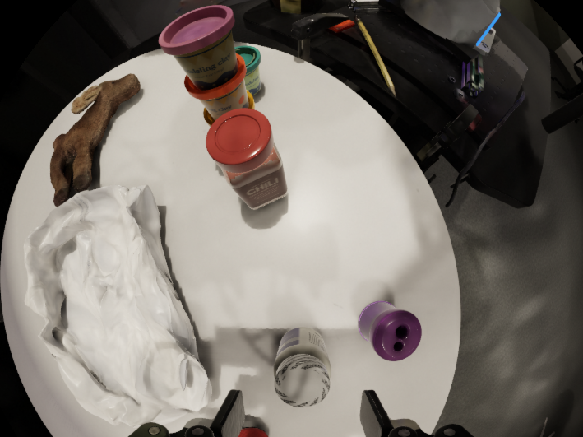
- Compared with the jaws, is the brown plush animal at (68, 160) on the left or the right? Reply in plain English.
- Relative to the gripper, the brown plush animal is on the left.
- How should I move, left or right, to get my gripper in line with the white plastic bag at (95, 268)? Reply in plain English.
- To line up with the white plastic bag, the gripper must shift left.
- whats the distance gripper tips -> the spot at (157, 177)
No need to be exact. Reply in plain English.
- The spot at (157, 177) sits 28cm from the gripper's fingertips.
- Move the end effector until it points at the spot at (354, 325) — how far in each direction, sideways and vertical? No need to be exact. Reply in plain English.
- The horizontal and vertical correction to target the spot at (354, 325) is 5cm right and 1cm up.
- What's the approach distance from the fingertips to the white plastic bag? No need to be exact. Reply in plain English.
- To be level with the white plastic bag, the gripper must still advance 11cm.
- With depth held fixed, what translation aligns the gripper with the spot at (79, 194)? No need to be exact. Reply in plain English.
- Getting the TCP in line with the spot at (79, 194) takes 27cm left and 16cm up.
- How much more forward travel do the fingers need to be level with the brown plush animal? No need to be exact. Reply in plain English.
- Counting only the direction the gripper points, the brown plush animal is ahead of the jaw tips by 9cm.
